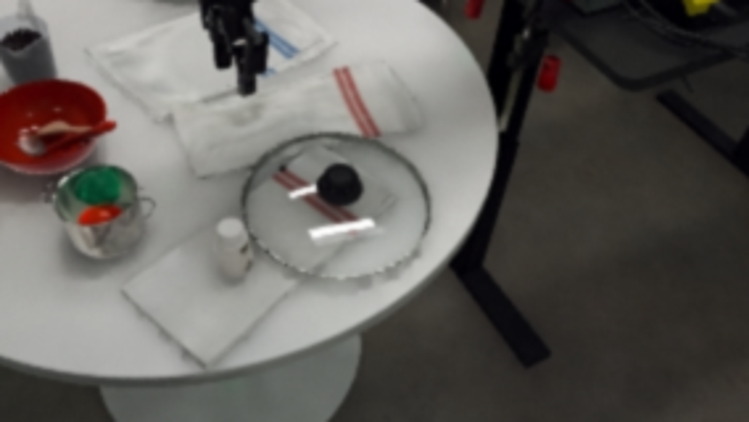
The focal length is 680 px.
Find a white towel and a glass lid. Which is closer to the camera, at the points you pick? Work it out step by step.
White towel: at (357, 106), depth: about 101.5 cm
Glass lid: at (375, 207), depth: about 84.9 cm
Comparison: 84.9 < 101.5
Closer to the camera: glass lid
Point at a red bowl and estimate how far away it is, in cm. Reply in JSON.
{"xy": [51, 106], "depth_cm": 94.3}
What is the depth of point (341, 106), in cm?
101.1
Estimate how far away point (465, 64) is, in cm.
111.3
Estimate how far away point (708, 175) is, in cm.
197.9
